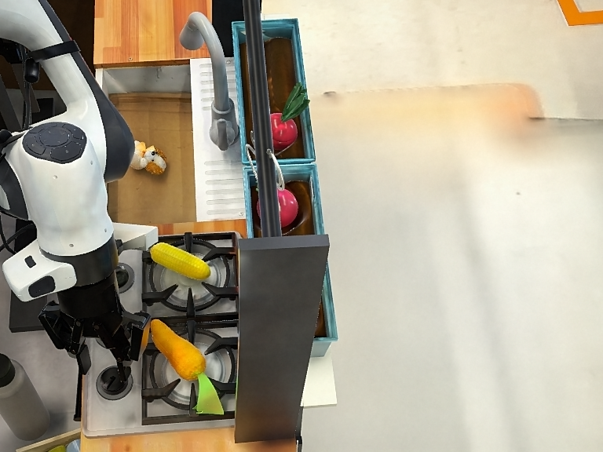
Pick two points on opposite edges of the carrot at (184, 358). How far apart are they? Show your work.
Real size ≈ 14.6 cm
Opposite edges: (162, 321), (217, 414)
Size in pixels = √((217 − 162)² + (414 − 321)²) = 108 px
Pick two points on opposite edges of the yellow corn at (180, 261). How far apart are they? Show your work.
Real size ≈ 3.2 cm
Opposite edges: (176, 272), (185, 251)
Size in pixels = √((185 − 176)² + (272 − 251)²) = 23 px
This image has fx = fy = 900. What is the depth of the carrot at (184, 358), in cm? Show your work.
Distance = focal length × real size ÷ size in pixels = 900 × 14.6 ÷ 108 = 121.7 cm
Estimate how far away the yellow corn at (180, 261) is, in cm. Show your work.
Distance = focal length × real size ÷ size in pixels = 900 × 3.2 ÷ 23 = 125.2 cm
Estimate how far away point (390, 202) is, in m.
2.06
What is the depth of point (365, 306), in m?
1.92
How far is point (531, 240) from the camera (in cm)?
202.3
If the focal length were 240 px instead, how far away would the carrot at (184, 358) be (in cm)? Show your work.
Distance = focal length × real size ÷ size in pixels = 240 × 14.6 ÷ 108 = 32.4 cm
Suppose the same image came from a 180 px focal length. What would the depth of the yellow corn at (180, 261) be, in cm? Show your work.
Distance = focal length × real size ÷ size in pixels = 180 × 3.2 ÷ 23 = 25.0 cm
